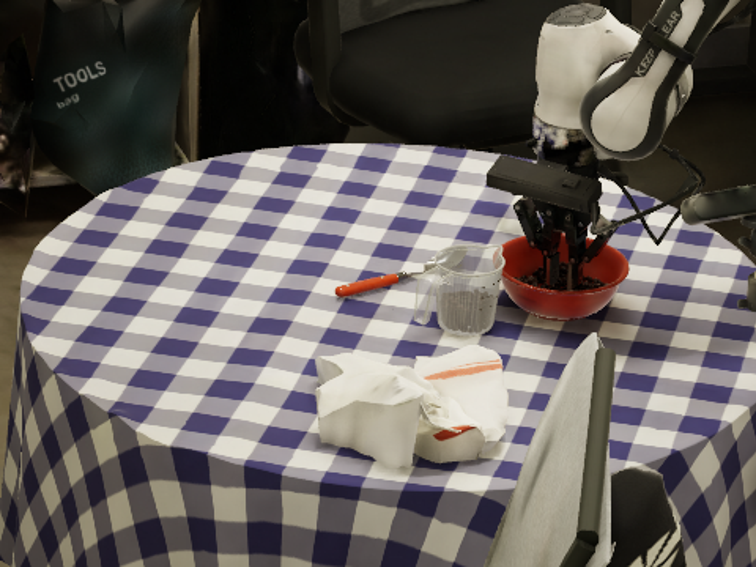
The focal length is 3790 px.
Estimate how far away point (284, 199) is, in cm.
471.9
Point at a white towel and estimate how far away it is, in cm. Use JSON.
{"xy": [396, 422], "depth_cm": 409.6}
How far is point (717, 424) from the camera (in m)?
4.258
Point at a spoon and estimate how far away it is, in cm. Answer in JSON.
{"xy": [366, 285], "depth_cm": 449.2}
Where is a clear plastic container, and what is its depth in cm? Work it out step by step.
Position in the image: (455, 287)
Opposite edges: (450, 332), (466, 244)
Span in pixels = √((466 - 450)² + (332 - 244)²) = 89 px
True span ≈ 10.8 cm
Distance from the camera = focal length · true span / span in pixels = 3790 · 10.8 / 89 = 459.9 cm
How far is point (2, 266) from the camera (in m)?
6.129
